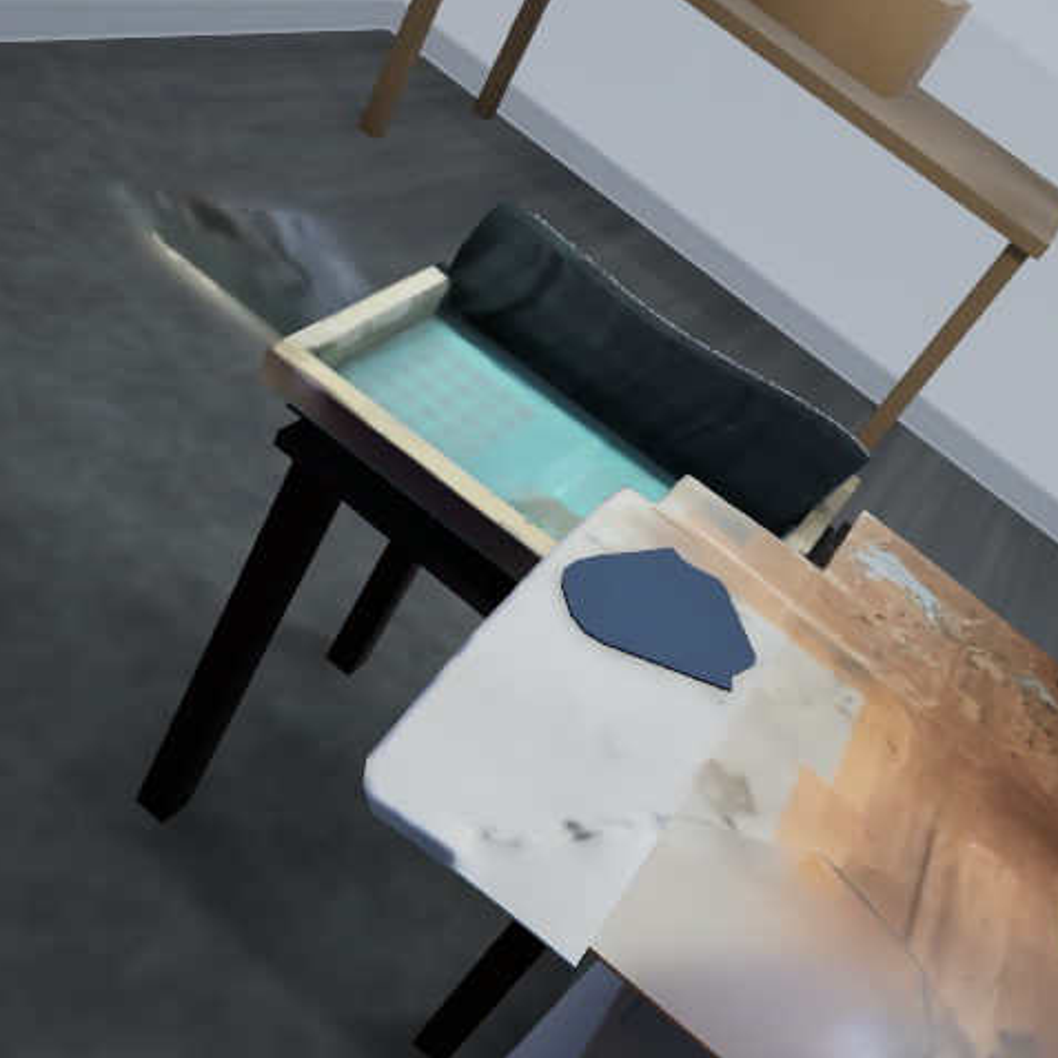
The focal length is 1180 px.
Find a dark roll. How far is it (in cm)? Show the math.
Position in the image: (486, 256)
Edge pixels: (468, 321), (547, 224)
Span in pixels = √((547 - 468)² + (321 - 224)²) = 125 px
Physical span ≈ 13.3 cm
Depth = focal length · physical span / span in pixels = 1180 · 13.3 / 125 = 125.6 cm
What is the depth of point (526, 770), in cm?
55.3
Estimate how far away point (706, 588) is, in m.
0.73
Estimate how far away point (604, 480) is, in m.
1.17
